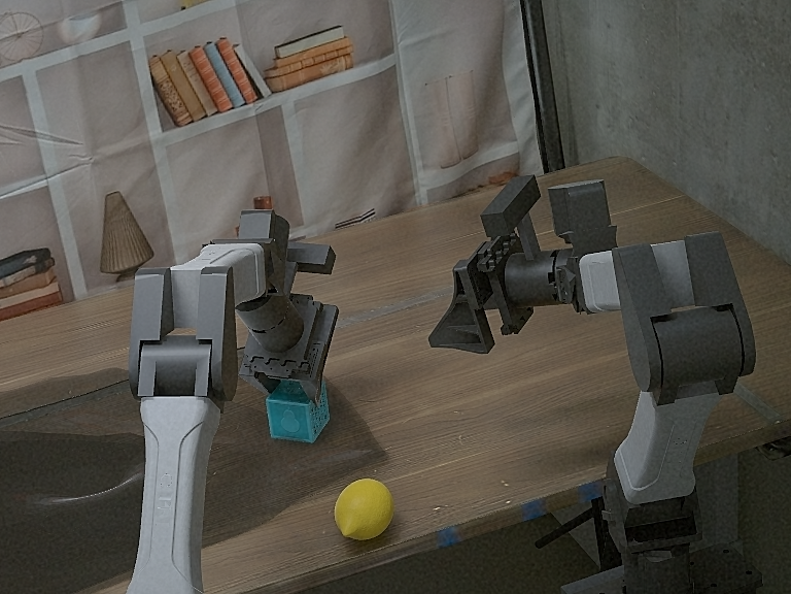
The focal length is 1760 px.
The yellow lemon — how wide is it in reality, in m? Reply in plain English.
Roughly 0.06m.
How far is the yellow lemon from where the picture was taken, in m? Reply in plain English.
About 1.85m.
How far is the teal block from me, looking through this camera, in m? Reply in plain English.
It's about 2.04m away.
